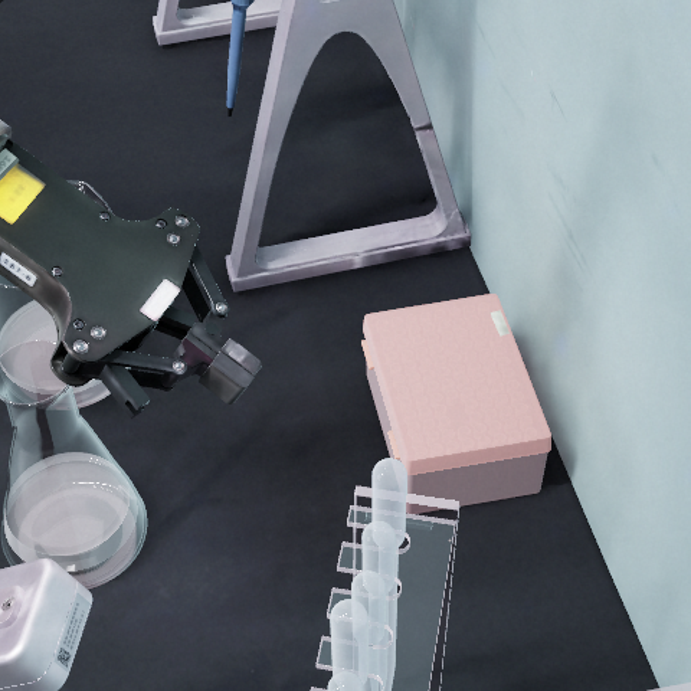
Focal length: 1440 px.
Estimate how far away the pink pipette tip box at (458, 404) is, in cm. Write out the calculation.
Physical size: about 12.5 cm
Edges: (430, 303), (486, 502)
Size in the image = sqrt((486 - 430)^2 + (502 - 303)^2) = 207 px
Distance from the camera = focal length * physical size / size in the image = 1440 * 12.5 / 207 = 87.0 cm
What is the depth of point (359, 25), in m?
0.830
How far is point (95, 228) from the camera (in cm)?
60.8
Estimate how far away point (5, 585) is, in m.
0.499
